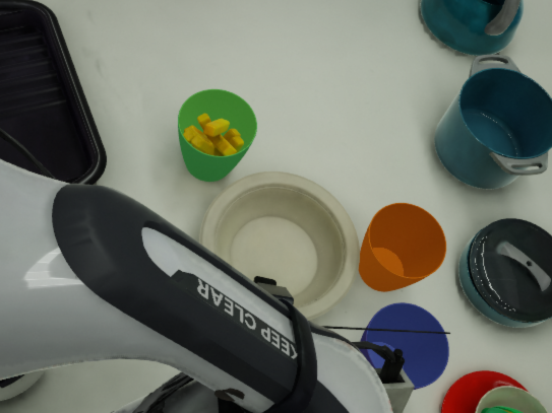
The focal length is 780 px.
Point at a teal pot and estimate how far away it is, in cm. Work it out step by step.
Pixel: (472, 136)
Edges: (470, 185), (529, 78)
Size in pixels = √((529 - 470)² + (185 - 78)²) = 122 px
True size ≈ 13.4 cm
Depth = focal length × true size / size in pixels = 780 × 13.4 / 122 = 85.7 cm
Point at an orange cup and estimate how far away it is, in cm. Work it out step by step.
Pixel: (409, 250)
Edges: (361, 247), (446, 247)
Size in pixels = 446 - 361 = 85 px
True size ≈ 8.1 cm
Depth = focal length × true size / size in pixels = 780 × 8.1 / 85 = 74.3 cm
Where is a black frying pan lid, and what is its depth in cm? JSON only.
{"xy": [532, 257], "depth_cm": 79.9}
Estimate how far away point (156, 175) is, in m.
0.808
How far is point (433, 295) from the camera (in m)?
0.804
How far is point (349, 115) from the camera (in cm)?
88.5
